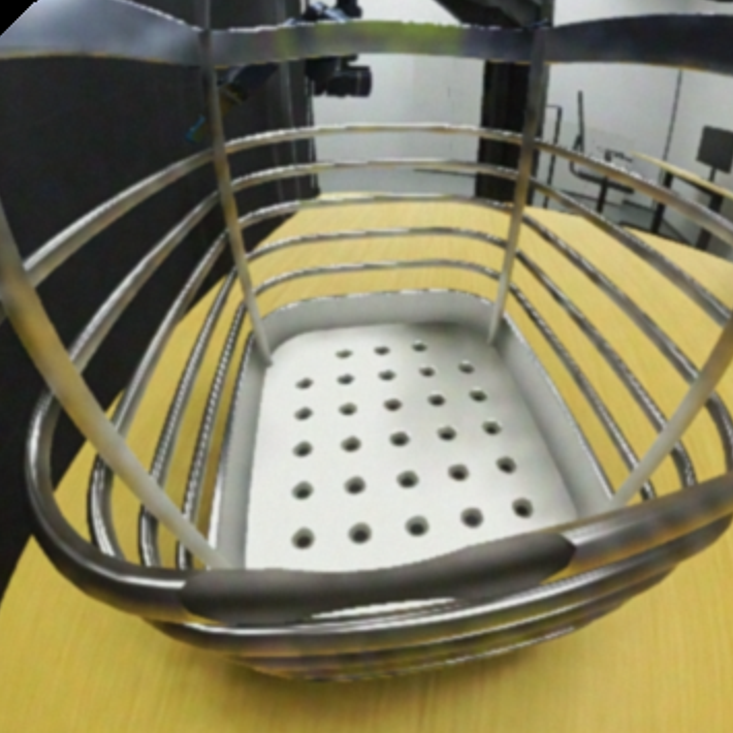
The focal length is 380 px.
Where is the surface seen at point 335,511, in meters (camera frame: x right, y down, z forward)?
(-0.006, 0.028, 0.071)

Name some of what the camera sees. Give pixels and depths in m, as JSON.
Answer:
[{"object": "metal utensil holder", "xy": [352, 513], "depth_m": 0.070}]

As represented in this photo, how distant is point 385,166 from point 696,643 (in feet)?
0.465

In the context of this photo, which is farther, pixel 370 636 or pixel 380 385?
pixel 380 385

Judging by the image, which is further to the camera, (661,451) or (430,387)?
(430,387)

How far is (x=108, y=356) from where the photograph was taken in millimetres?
561

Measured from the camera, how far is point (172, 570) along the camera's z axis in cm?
1.4

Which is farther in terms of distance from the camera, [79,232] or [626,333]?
[626,333]

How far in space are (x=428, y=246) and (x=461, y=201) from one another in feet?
0.365

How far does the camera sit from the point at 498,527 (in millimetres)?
65

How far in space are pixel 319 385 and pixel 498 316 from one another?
0.176 feet

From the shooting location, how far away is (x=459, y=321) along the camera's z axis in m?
0.121

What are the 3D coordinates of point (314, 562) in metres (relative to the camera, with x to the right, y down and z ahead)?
(-0.010, 0.036, 0.063)

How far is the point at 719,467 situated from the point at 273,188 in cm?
121.1

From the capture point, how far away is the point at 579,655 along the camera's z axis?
0.169 ft

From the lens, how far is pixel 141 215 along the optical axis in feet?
1.960

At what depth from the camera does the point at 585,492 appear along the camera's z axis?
0.213 feet

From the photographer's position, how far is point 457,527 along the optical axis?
66 mm
